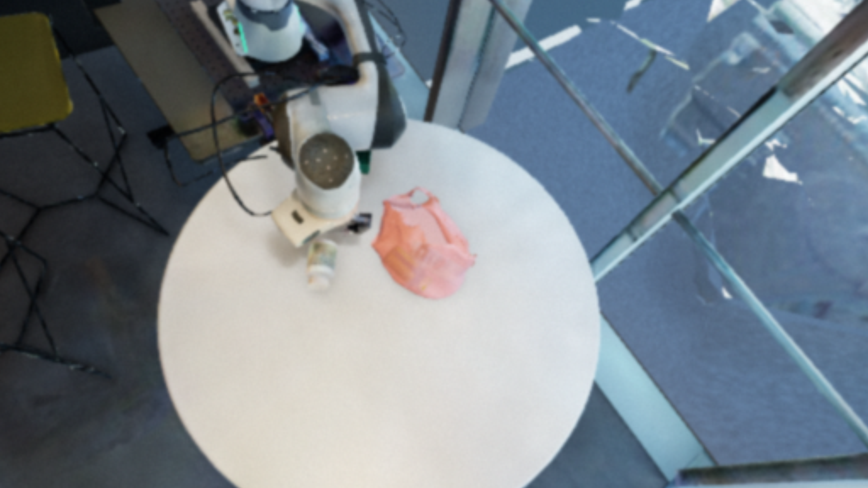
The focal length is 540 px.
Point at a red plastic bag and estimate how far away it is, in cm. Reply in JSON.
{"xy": [404, 227], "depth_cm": 107.4}
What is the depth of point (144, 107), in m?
2.328
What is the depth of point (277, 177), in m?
1.178
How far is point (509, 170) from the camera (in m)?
1.340
